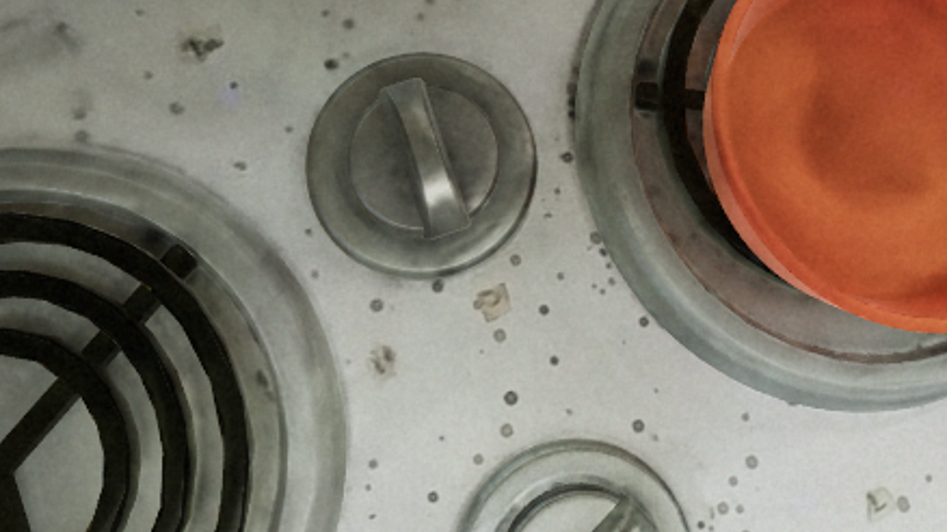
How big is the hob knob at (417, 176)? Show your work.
Actual size ~ 3.5 cm
Edge pixels: (398, 235), (447, 88)
Size in pixels = sqrt((447 - 398)**2 + (235 - 88)**2) = 155 px
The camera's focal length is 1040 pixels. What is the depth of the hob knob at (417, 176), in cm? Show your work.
Depth = focal length * actual size / size in pixels = 1040 * 3.5 / 155 = 23.5 cm
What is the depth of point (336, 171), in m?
0.235
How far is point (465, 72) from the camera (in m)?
0.244
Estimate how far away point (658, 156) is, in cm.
24.4
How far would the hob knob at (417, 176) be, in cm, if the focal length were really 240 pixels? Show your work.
Depth = focal length * actual size / size in pixels = 240 * 3.5 / 155 = 5.4 cm
